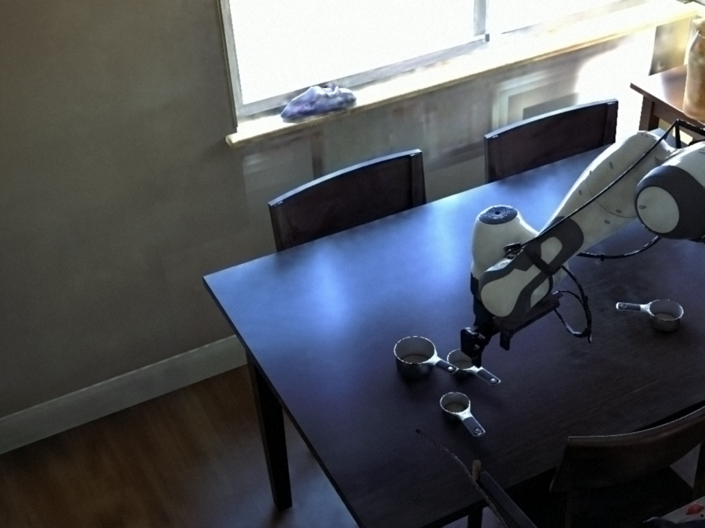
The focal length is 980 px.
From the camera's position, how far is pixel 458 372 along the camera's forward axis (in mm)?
2026

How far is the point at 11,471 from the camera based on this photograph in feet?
9.56

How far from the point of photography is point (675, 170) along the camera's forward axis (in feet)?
4.36

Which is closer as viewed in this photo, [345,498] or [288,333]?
[345,498]

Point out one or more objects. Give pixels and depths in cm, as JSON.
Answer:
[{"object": "crumpled cloth", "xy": [308, 101], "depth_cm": 281.4}, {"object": "large metal measuring cup", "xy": [416, 364], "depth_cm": 201.1}, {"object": "small metal measuring cup", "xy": [455, 404], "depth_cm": 197.3}]

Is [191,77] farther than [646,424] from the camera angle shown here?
Yes

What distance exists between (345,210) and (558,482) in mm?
994

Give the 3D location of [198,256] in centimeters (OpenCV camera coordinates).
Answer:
(-46.5, -2.2, 295.1)

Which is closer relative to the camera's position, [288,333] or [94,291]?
[288,333]

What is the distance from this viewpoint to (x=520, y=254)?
1.59m

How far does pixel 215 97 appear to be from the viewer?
8.853 feet

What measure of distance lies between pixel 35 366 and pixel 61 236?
0.44 m

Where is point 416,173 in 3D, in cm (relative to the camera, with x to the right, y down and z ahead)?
(16.8, -23.9, 257.8)

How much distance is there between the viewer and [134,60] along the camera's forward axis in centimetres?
253.7

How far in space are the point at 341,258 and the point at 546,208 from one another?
0.56 m

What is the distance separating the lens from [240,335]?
2187 mm

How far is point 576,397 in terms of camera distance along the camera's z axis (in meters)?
1.97

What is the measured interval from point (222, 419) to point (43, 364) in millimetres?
565
